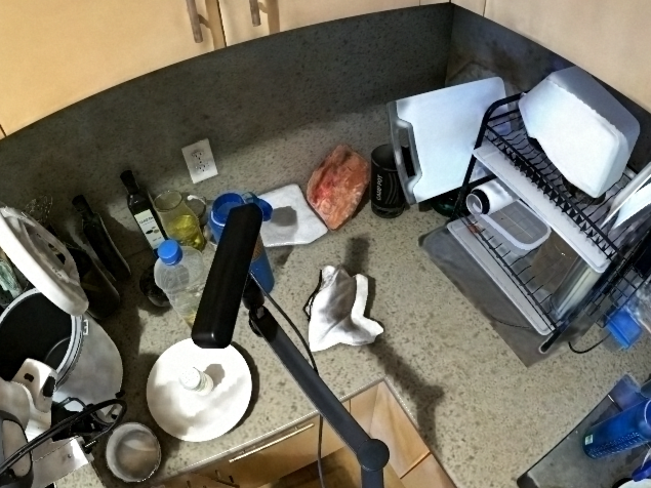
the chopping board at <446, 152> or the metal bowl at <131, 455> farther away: The chopping board
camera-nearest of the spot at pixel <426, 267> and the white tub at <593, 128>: The white tub at <593, 128>
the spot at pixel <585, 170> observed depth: 61.8 cm
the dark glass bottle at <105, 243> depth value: 87.0 cm
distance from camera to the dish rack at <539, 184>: 69.3 cm
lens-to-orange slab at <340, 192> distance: 104.7 cm
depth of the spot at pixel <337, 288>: 87.2 cm
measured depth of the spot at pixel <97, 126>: 74.6 cm
